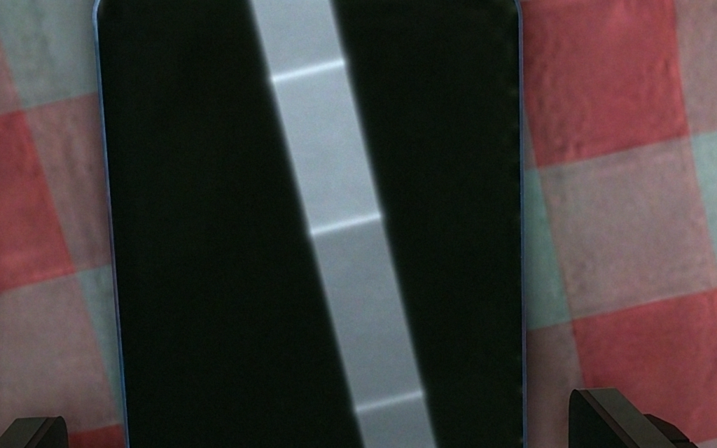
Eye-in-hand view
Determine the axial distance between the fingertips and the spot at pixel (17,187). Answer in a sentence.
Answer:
The spot at pixel (17,187) is 13 mm ahead.
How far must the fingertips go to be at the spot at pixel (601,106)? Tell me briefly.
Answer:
roughly 79 mm
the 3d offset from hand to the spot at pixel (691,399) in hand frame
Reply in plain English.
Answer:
Should be 73 mm to the right, 1 mm up and 12 mm forward.
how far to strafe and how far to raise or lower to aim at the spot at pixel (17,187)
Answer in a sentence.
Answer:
Correction is 55 mm to the left and 44 mm up.
